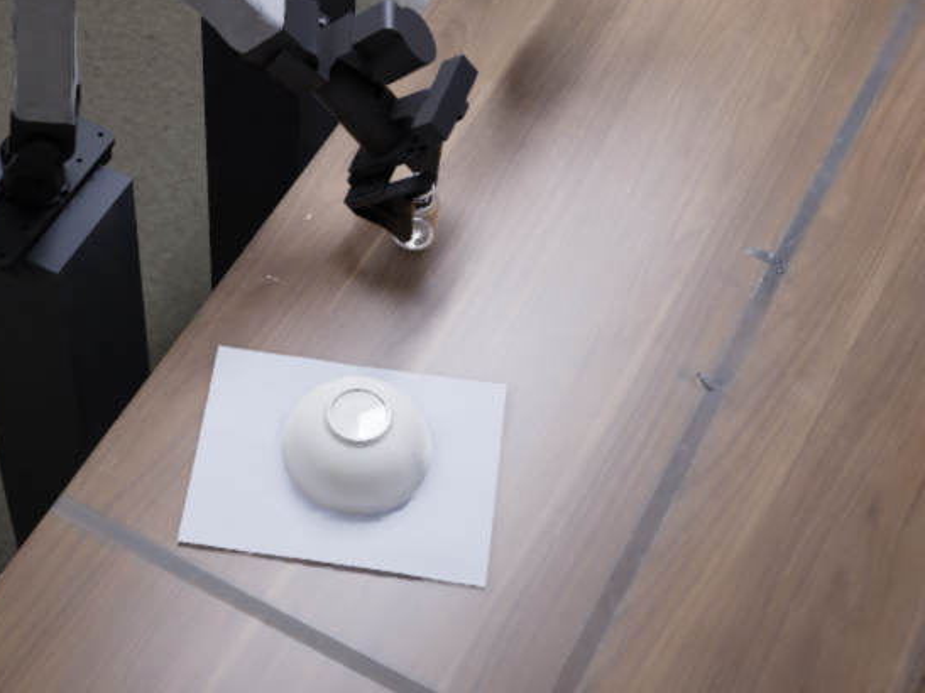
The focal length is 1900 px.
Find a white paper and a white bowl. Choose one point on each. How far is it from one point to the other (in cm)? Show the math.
White paper: pixel (426, 531), depth ≈ 172.7 cm
White bowl: pixel (364, 441), depth ≈ 170.9 cm
Difference across the image ≈ 10.1 cm
Depth difference = 172.7 - 170.9 = 1.8 cm
Straight-line distance = √(difference across the image² + depth difference²) = √(10.1² + 1.8²) = 10.3 cm
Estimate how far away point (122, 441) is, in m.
1.784
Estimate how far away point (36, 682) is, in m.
1.644
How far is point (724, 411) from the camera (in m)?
1.806
